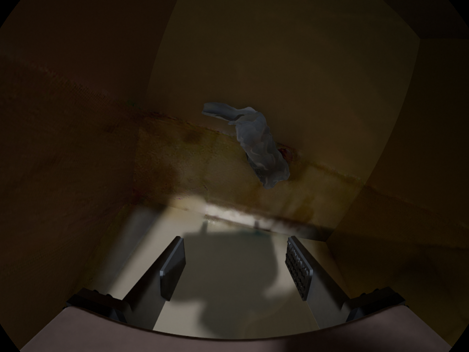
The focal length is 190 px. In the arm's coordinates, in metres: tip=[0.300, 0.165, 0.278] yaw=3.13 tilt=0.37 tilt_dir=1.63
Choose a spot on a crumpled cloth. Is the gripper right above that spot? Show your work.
Crumpled cloth: pixel (253, 144)
Where the gripper would land: (231, 160)
Offset right in the picture ≈ 0.027 m
Offset up in the picture ≈ 0.047 m
Picture right, in the arm's axes = (cos(yaw), sin(yaw)) = (cos(3.13), sin(3.13)) = (-1.000, 0.012)
Picture up, in the arm's axes = (-sin(yaw), cos(yaw)) = (-0.012, -1.000)
Move = offset right × picture right + offset up × picture up = 0.027 × (-1.000, 0.012) + 0.047 × (-0.012, -1.000) = (-0.028, -0.047) m
New position = tip + move = (0.300, 0.165) + (-0.028, -0.047) = (0.272, 0.118) m
Distance to move = √((-0.028)² + (-0.047)²) = 0.055 m
Lined up (within 0.02 m)? 0.055 ≥ 0.02, so no
